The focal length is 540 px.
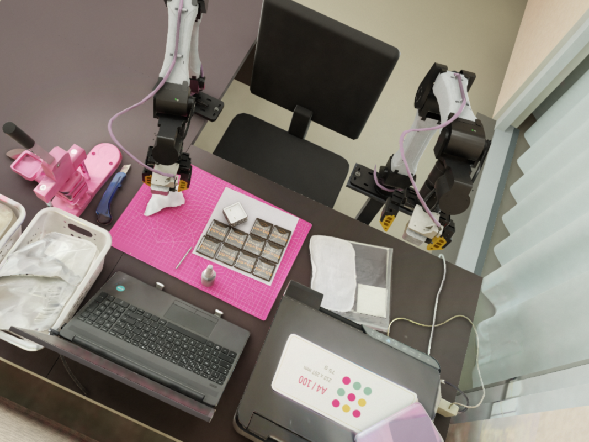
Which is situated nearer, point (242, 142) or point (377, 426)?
point (377, 426)

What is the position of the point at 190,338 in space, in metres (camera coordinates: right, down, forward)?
(-0.238, 0.268, 1.238)

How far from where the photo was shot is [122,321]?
1206 mm

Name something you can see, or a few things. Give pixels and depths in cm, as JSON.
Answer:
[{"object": "black office chair", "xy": [353, 75], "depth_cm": 159.5}, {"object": "blue utility knife", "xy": [109, 194], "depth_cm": 139.9}, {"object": "clear plastic bag", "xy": [373, 317], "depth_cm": 140.0}, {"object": "pink cutting mat", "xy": [140, 235], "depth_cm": 138.2}, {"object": "white cloth", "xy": [332, 277], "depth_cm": 142.1}, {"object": "grey laptop", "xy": [193, 367], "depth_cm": 117.5}]

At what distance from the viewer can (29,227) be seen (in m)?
1.22

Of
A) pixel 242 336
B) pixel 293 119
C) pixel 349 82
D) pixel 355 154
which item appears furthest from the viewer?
pixel 355 154

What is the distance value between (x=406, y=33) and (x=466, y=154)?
6.692 ft

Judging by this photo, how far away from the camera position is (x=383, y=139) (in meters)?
2.54

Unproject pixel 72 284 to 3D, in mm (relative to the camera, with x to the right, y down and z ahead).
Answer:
(-491, 139, 1198)

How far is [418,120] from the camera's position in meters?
1.26

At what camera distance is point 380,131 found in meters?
2.56

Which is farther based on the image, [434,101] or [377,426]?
[434,101]

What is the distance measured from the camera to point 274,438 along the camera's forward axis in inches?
42.29

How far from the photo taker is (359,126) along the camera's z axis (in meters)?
1.78

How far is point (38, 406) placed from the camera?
6.097ft

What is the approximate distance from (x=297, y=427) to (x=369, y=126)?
1.74 metres

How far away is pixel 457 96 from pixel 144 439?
1.53 metres

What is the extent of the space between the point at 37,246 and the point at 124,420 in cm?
92.8
